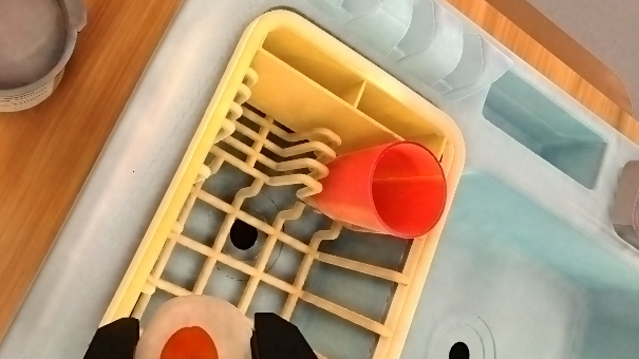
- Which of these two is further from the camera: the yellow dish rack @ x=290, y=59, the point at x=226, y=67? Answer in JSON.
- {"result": "yellow dish rack @ x=290, y=59"}
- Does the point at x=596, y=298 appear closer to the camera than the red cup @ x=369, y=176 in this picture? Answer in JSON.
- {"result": false}
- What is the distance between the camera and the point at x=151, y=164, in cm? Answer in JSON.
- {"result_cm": 17.1}
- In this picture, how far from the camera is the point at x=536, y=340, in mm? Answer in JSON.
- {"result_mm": 382}
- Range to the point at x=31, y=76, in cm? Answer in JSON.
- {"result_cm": 17.3}
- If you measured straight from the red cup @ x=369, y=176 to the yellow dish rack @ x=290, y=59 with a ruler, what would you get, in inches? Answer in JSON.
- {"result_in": 2.7}
